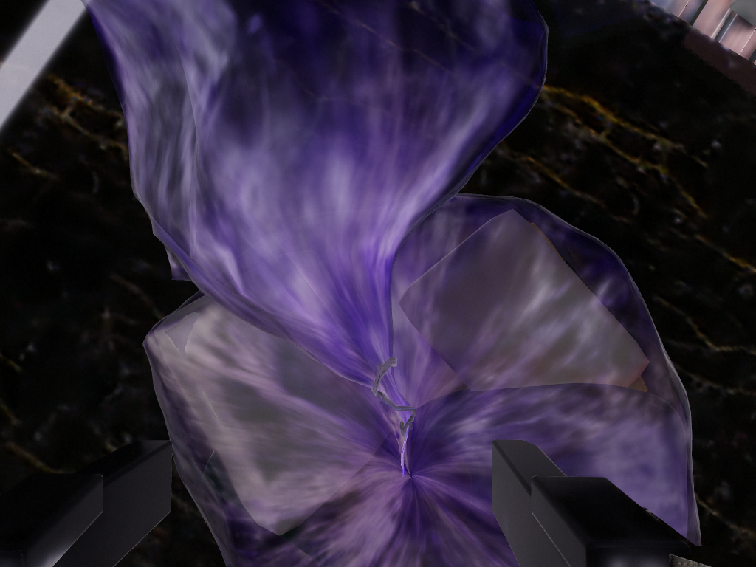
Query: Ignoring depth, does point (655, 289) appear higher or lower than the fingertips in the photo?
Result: Higher
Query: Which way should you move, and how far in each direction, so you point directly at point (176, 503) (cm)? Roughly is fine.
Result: Left: 10 centimetres / down: 7 centimetres
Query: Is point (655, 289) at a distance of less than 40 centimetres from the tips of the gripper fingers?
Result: Yes
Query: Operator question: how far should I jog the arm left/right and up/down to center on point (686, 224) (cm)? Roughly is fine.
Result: Right: 18 centimetres / up: 8 centimetres
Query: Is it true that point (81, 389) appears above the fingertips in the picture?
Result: Yes
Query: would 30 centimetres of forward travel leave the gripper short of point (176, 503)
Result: No
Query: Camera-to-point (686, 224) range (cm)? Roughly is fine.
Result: 32 centimetres
